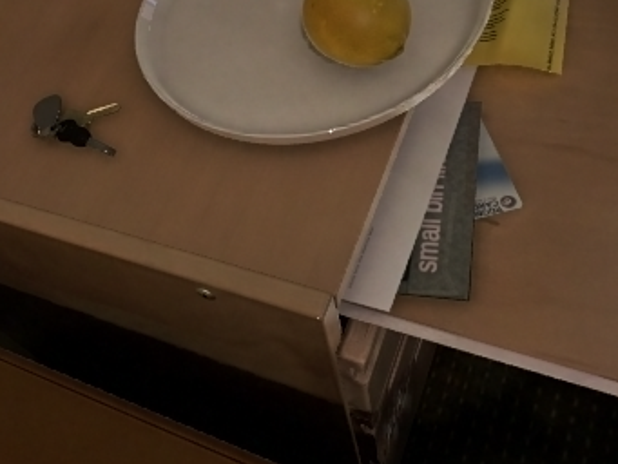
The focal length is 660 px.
Measured point to point, the dark grey packet at x=434, y=274 and pixel x=240, y=91 are 0.19 m apart.
Relative to the camera, the dark grey packet at x=434, y=274 sits at a depth of 0.43 m.
Looking through the camera, the yellow lemon at x=359, y=17 is about 0.43 m away.
The distance between the lens and pixel x=107, y=122 is 0.49 m.
The picture puts pixel x=591, y=205 at a depth of 0.45 m.
Along the camera's viewing axis, the plastic card at x=492, y=187 is 0.46 m out.
Seen from the camera, pixel x=406, y=48 lies at a depth of 0.48 m.
Pixel x=292, y=341 appears at a camera distance of 0.44 m.
